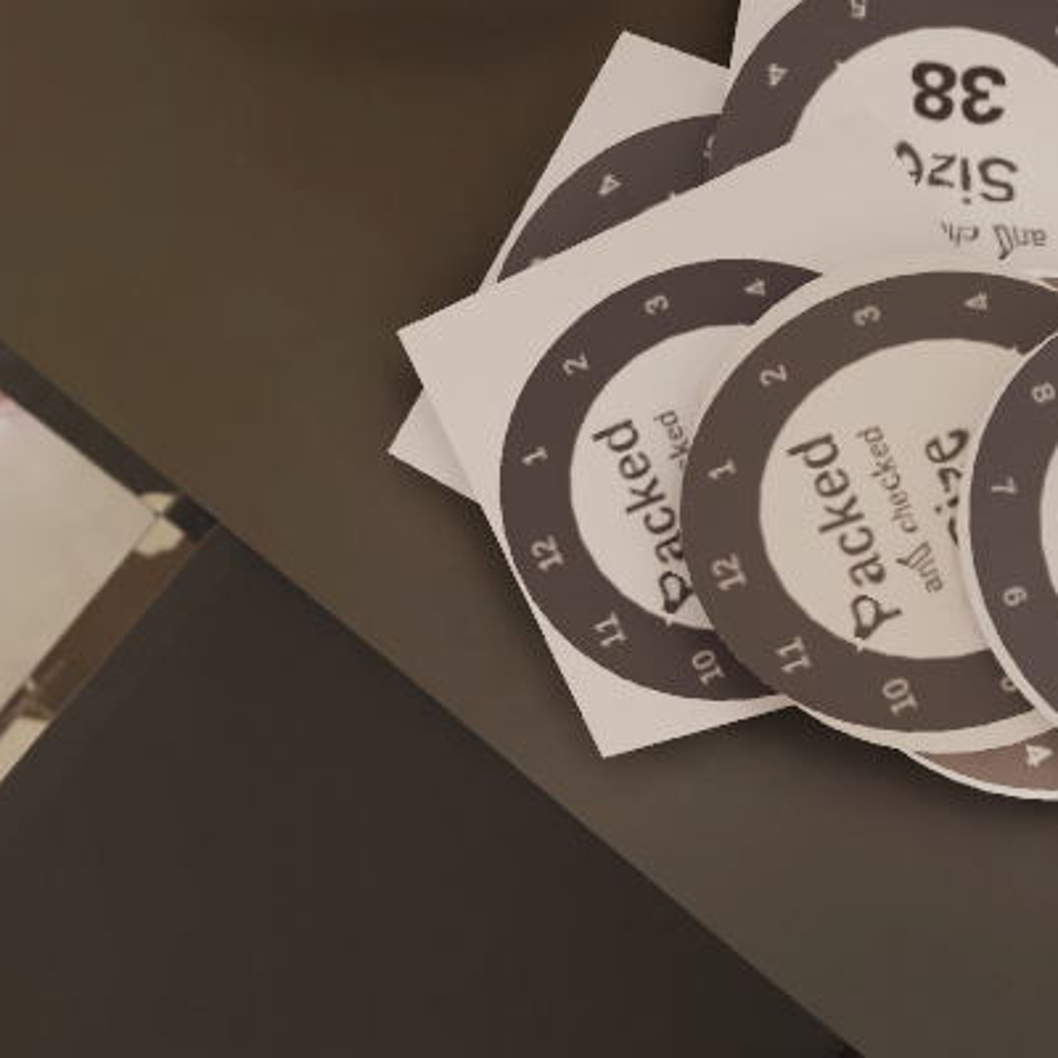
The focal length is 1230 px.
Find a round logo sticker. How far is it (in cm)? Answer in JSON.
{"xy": [763, 532], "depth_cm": 12.3}
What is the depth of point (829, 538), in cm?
12.4
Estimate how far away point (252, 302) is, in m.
0.136
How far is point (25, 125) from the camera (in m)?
0.140
